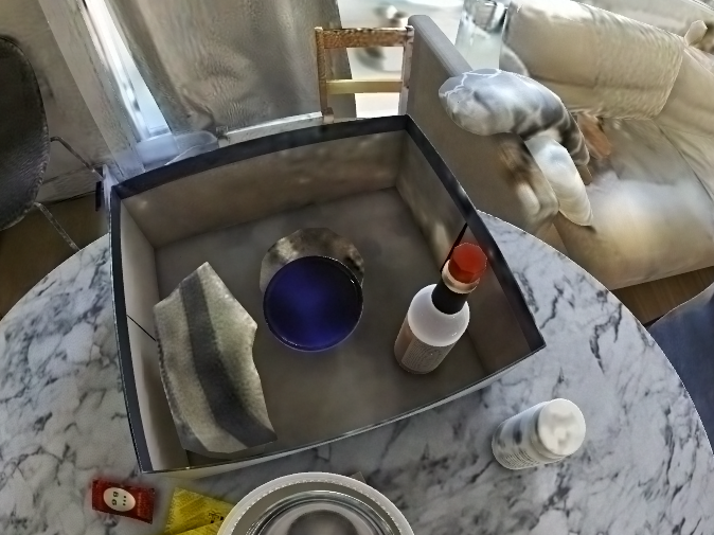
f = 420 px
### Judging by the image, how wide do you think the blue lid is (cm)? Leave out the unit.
8.6

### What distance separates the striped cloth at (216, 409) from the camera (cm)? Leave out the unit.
28.7

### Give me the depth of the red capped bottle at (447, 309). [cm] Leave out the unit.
28.7

